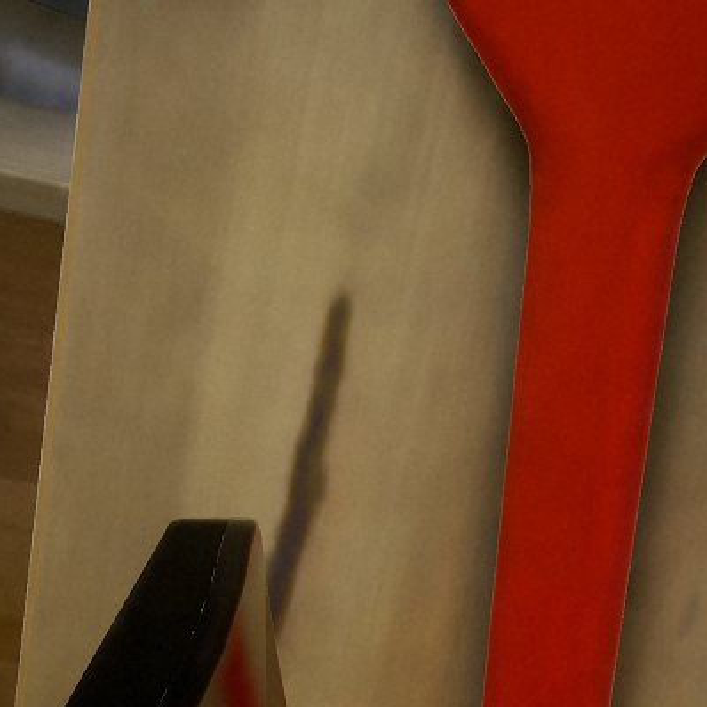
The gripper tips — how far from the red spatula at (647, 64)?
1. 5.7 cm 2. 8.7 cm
2
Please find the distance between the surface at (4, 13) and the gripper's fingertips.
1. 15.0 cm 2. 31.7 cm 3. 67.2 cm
2
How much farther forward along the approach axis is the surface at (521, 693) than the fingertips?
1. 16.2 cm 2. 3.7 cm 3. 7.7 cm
3
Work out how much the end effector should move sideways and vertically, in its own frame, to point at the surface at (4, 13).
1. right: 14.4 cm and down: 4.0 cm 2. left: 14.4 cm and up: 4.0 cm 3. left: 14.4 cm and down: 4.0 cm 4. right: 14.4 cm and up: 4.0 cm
2
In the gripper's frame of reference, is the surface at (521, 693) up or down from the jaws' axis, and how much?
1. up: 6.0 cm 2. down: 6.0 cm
2
